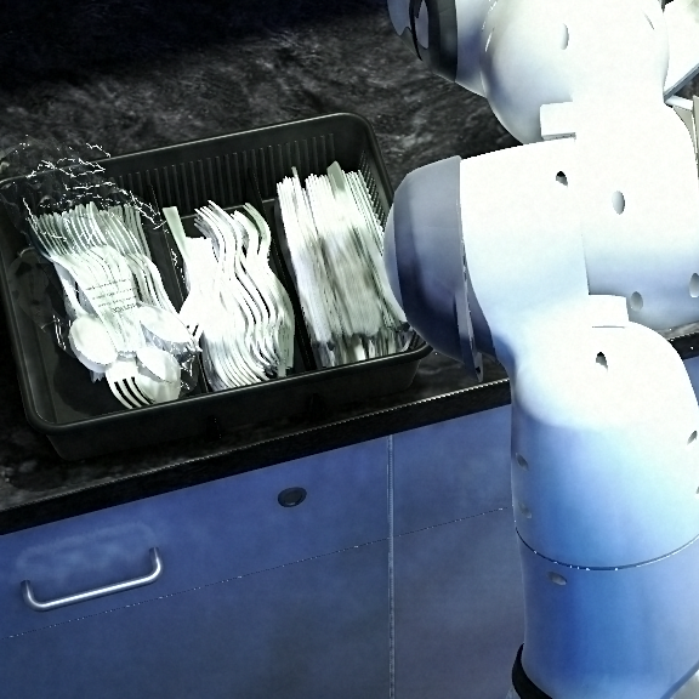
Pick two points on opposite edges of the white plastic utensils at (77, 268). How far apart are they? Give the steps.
Actual size ≈ 13.0 cm
Edges: (7, 278), (179, 256)
Apparent size = √((179 − 7)² + (278 − 256)²) = 173 px
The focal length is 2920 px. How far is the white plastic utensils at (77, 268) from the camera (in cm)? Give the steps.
Distance from the camera = focal length × actual size / apparent size = 2920 × 13.0 / 173 = 219.4 cm
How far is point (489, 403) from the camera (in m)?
2.244
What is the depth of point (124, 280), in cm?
218.2
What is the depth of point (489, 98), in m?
1.626
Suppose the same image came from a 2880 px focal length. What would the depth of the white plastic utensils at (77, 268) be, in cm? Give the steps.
Distance from the camera = focal length × actual size / apparent size = 2880 × 13.0 / 173 = 216.4 cm
